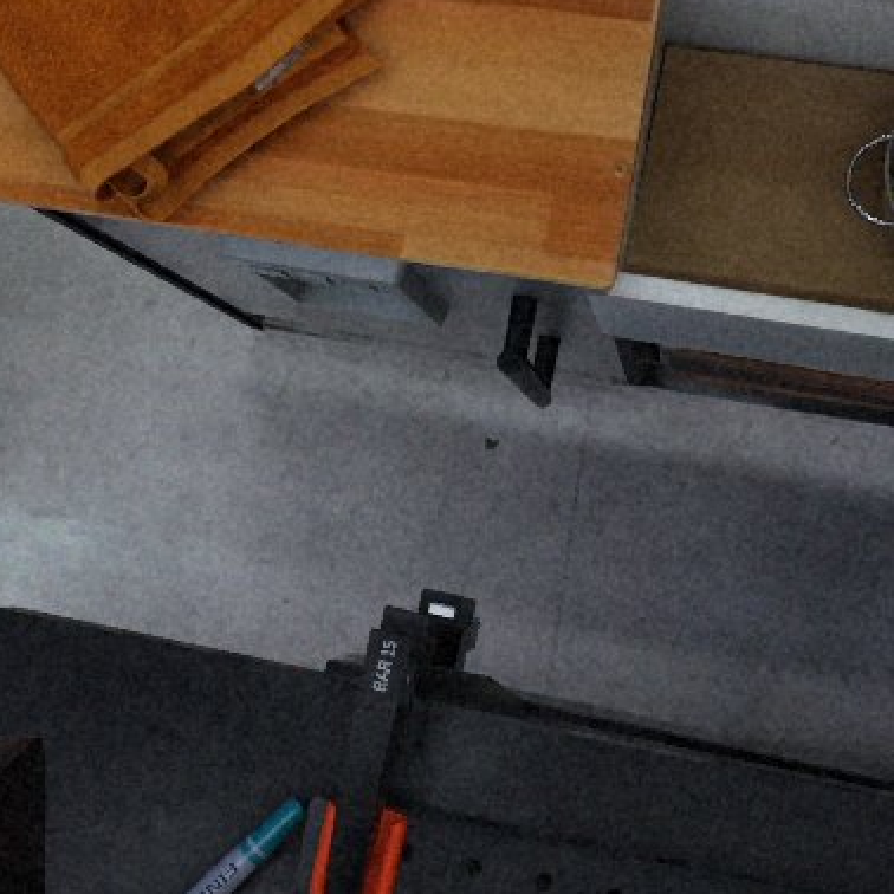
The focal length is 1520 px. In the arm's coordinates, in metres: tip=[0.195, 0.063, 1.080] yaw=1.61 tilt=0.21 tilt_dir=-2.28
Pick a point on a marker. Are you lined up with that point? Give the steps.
Marker: pixel (214, 883)
Where the gripper would land: (665, 593)
Offset right in the image ≈ -0.158 m
Offset up in the image ≈ -0.092 m
Image right, in the arm's axes = (cos(yaw), sin(yaw)) = (cos(1.61), sin(1.61)) = (-0.039, 0.999)
Image up, in the arm's axes = (-sin(yaw), cos(yaw)) = (-0.999, -0.039)
Move = offset right · image right + offset up · image up = -0.158 · (-0.039, 0.999) + (-0.092) · (-0.999, -0.039) = (0.098, -0.154) m
Target = tip + move = (0.195, 0.063) + (0.098, -0.154) = (0.293, -0.091) m
Length of the move = √(0.098² + (-0.154)²) = 0.183 m
Lined up (within 0.02 m)? 0.183 ≥ 0.02, so no
